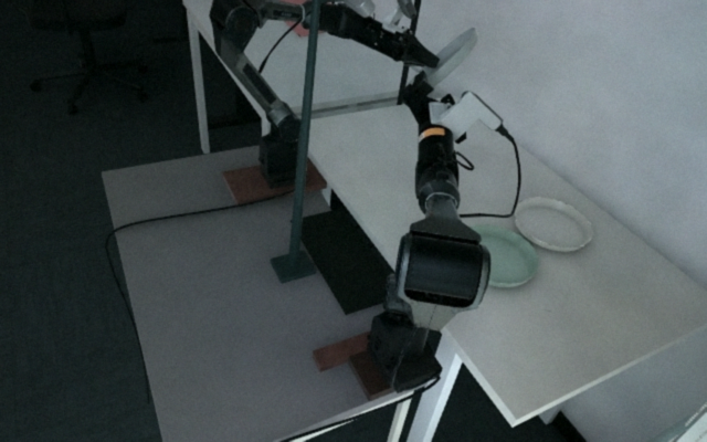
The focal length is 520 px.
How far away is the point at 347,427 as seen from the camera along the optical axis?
5.244 ft

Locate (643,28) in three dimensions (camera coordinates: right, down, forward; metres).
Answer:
(0.629, -0.418, 1.133)

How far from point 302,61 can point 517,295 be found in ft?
3.813

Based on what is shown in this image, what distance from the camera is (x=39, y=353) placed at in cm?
168.8

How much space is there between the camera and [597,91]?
1271 millimetres

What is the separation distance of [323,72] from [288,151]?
62.4 centimetres

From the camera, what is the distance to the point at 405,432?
5.260ft

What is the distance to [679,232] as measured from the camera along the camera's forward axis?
1.167 m

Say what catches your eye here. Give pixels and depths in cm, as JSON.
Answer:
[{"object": "black mat", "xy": [367, 285], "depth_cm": 110.2}, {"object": "grey round dish", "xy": [457, 56], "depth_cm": 93.3}, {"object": "white round dish", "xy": [559, 229], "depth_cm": 124.8}]

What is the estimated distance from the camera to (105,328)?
178.3cm

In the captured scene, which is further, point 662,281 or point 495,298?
point 662,281

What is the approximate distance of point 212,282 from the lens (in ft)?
3.519

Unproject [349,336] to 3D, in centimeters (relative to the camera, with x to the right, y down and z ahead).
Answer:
(-0.7, 22.2, 100.2)

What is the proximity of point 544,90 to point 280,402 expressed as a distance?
1.064 metres

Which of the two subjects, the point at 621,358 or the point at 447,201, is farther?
the point at 621,358

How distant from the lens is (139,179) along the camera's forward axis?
130.6 cm

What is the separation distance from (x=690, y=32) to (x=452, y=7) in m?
0.779

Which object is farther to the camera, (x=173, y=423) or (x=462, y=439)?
(x=462, y=439)
